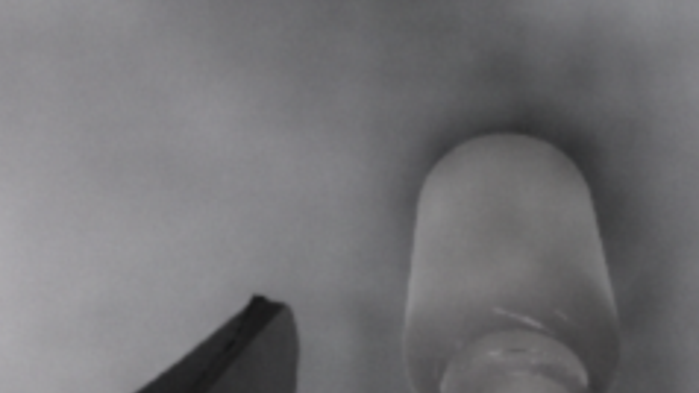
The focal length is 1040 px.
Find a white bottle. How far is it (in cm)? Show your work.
Location: (486, 200)
Edges: (411, 279), (607, 269)
Size in the image = √((607 − 411)² + (279 − 269)²) = 196 px
Physical size ≈ 2.8 cm
Distance from the camera = focal length × physical size ÷ size in the image = 1040 × 2.8 ÷ 196 = 14.9 cm
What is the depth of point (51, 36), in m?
0.169
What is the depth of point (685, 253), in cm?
18.9
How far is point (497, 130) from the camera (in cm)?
17.7
